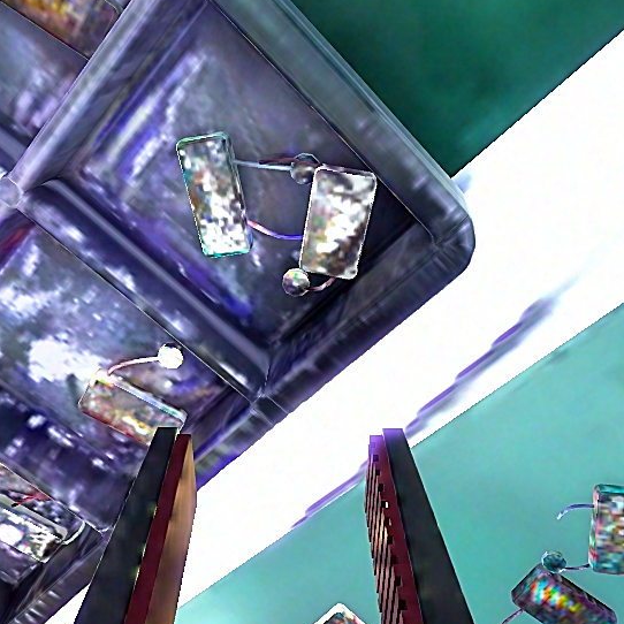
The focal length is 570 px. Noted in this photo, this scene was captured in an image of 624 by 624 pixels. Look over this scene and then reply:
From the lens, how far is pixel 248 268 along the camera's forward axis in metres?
0.155

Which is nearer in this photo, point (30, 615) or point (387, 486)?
point (387, 486)

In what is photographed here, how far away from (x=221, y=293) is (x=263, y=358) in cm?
2.2

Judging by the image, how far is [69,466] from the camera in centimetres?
17.7

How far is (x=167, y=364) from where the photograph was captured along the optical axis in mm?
166

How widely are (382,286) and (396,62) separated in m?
0.078

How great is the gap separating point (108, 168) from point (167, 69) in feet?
0.098

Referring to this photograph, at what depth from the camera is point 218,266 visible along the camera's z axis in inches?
6.11

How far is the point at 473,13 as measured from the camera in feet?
0.538

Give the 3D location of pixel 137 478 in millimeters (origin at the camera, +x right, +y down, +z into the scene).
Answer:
(-35, 33, 113)

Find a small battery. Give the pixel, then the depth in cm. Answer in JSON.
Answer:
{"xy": [335, 246], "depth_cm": 14.5}

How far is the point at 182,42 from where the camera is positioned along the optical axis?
131mm

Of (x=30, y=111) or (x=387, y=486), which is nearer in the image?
(x=387, y=486)

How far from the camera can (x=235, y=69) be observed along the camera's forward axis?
0.133 metres

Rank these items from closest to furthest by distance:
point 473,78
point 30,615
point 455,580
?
point 455,580 < point 473,78 < point 30,615

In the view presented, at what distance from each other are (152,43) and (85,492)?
13.1 centimetres

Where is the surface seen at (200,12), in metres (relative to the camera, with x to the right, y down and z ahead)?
(-0.026, -0.069, 0.128)

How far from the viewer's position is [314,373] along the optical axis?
147mm
